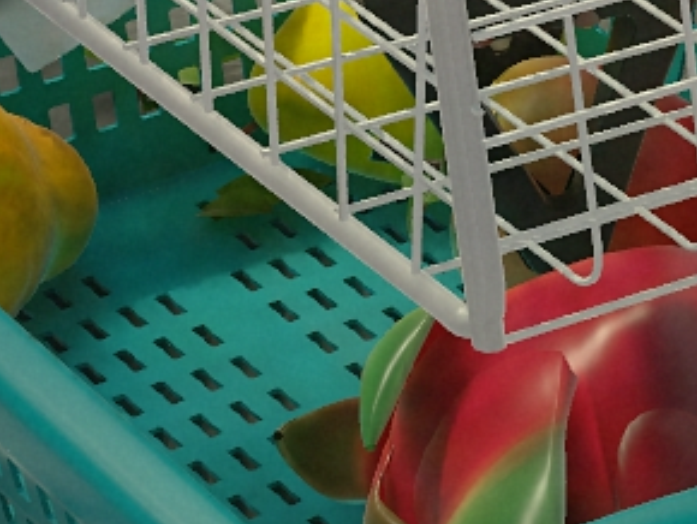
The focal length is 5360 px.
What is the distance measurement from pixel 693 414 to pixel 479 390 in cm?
3.8

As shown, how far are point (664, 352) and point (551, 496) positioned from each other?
4.5 centimetres

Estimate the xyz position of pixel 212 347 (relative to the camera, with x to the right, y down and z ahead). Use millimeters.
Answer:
(-28, 17, 1092)

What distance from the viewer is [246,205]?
113.5 cm

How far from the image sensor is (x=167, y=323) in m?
1.102

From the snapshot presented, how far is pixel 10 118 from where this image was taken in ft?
3.539

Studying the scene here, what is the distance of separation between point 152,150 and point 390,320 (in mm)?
82

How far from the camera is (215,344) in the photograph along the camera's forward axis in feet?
3.606

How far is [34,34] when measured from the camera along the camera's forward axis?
1.037 m

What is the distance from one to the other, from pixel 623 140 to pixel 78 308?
136 mm

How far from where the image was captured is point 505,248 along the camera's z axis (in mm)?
595

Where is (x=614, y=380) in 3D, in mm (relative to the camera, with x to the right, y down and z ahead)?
(45, 20, 911)

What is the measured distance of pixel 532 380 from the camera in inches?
35.96

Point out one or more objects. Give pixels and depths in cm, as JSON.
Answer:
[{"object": "white wire basket", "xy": [609, 212], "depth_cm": 57.9}]

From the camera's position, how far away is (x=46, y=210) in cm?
107.9
